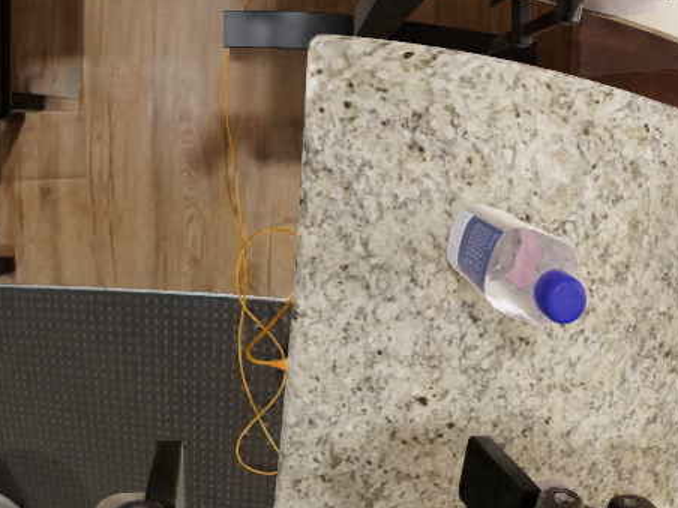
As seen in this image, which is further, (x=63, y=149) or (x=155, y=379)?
(x=155, y=379)

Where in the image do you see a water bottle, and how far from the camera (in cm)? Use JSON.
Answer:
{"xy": [497, 255], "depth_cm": 36.5}

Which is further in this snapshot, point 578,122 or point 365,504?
point 365,504

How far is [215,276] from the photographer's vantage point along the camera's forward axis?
135.8cm

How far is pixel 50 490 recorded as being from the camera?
4.805ft

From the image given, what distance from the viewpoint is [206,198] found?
1316mm

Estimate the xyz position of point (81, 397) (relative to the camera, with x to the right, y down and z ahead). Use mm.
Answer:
(-718, 390, 1404)

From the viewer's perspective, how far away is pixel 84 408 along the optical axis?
1411mm

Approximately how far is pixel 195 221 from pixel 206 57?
40.0 cm

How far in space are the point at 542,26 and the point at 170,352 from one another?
1.196m

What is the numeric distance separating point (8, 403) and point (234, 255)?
0.830 m

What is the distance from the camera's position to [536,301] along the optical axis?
334 millimetres

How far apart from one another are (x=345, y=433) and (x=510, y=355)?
18.0cm

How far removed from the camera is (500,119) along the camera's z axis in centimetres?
47.2

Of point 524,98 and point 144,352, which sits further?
point 144,352

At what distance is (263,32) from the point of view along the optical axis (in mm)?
1156

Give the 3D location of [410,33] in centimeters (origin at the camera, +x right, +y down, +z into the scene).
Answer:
(16.8, -48.5, 116.8)

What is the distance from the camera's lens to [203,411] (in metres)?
1.433
